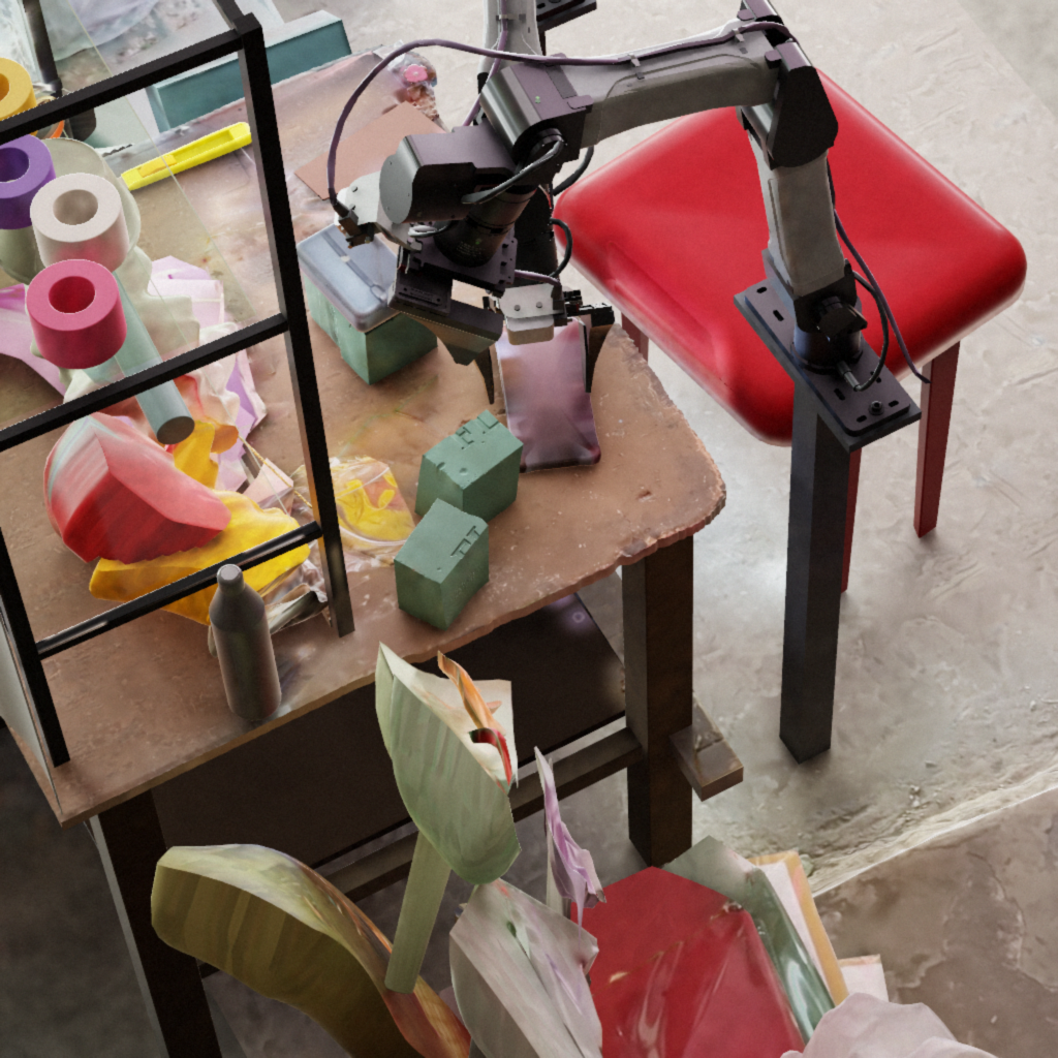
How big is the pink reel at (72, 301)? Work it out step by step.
Real size ≈ 8.5 cm
Endpoints: (63, 261), (89, 367)
Size in pixels = sqrt((89 - 63)^2 + (367 - 261)^2) = 109 px
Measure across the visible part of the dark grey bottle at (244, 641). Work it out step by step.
Real size ≈ 4.8 cm
Endpoints: (215, 647), (270, 636)
Size in pixels = sqrt((270 - 215)^2 + (647 - 636)^2) = 56 px
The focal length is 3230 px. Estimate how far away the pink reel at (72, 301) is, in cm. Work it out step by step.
Depth = focal length * real size / size in pixels = 3230 * 8.5 / 109 = 251.9 cm
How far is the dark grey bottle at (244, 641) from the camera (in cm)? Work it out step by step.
Depth = focal length * real size / size in pixels = 3230 * 4.8 / 56 = 276.9 cm
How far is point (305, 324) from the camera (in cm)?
255.1
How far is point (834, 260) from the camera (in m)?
2.914
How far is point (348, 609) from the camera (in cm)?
288.3
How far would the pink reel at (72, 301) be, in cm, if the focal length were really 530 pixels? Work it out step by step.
Depth = focal length * real size / size in pixels = 530 * 8.5 / 109 = 41.3 cm
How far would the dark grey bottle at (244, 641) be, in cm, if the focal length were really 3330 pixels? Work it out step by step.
Depth = focal length * real size / size in pixels = 3330 * 4.8 / 56 = 285.4 cm
